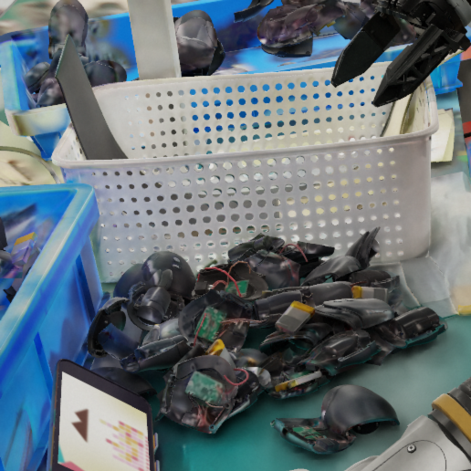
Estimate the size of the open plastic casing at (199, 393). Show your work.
Real size ~ 6.3 cm
Edge pixels: (183, 426), (219, 356)
Size in pixels = sqrt((219 - 183)**2 + (426 - 356)**2) = 79 px
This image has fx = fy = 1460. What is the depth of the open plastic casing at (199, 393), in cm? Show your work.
Depth = focal length * real size / size in pixels = 1460 * 6.3 / 79 = 116.4 cm
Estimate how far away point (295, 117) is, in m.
1.540
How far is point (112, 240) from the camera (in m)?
1.348
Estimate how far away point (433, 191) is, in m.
1.482
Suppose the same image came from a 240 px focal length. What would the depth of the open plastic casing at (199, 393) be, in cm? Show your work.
Depth = focal length * real size / size in pixels = 240 * 6.3 / 79 = 19.1 cm
